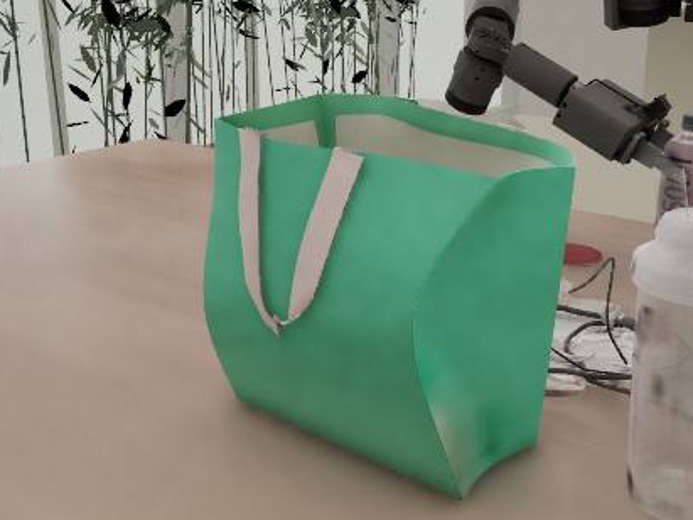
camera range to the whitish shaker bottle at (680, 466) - 56.3 centimeters
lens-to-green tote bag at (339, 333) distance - 58.2 centimeters
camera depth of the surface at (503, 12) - 119.3 centimeters
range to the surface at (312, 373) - 63.2 centimeters
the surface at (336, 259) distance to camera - 57.3 centimeters
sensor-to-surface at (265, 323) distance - 64.7 centimeters
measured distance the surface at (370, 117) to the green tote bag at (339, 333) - 20.9 centimeters
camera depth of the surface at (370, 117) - 70.6 centimeters
